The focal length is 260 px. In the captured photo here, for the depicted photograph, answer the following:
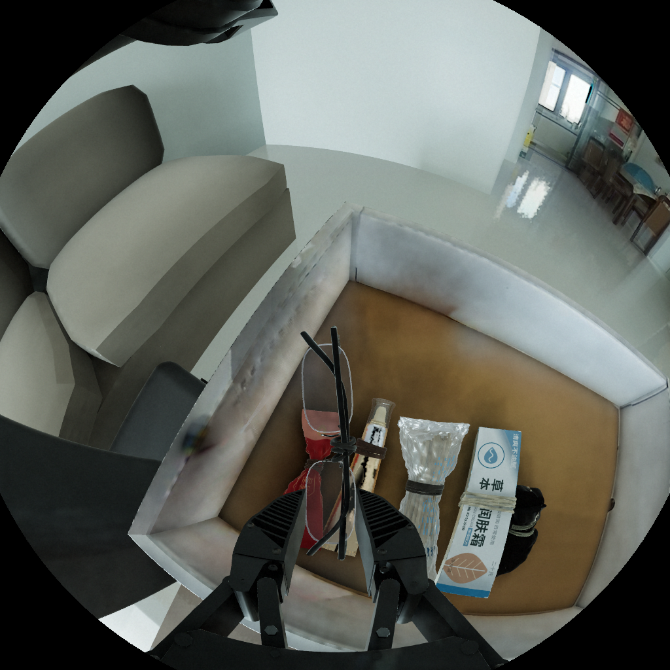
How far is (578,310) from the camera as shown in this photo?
0.552 ft

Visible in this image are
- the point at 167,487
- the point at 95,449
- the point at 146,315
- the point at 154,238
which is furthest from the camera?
the point at 154,238

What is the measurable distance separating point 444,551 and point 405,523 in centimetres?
13.6

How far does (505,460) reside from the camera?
0.163 meters

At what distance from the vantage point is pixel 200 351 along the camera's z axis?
2.630 ft

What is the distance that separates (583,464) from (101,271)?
103.1 cm

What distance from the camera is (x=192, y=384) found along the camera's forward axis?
0.522 m

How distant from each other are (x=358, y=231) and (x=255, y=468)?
247mm

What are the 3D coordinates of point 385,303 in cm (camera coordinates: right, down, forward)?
(5.9, -3.6, 28.9)

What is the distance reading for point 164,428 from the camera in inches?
18.01

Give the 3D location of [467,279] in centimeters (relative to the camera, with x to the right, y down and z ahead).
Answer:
(12.9, -5.4, 22.2)

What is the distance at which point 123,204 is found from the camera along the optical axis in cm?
65.2

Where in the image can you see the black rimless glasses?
(330,501)

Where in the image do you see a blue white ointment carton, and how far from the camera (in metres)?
(492, 510), 0.137 metres

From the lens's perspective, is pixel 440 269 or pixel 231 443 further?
pixel 440 269

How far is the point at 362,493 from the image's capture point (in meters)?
0.129

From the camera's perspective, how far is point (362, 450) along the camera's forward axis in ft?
0.623

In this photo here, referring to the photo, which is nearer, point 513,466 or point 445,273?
point 513,466

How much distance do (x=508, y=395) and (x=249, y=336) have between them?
0.265m
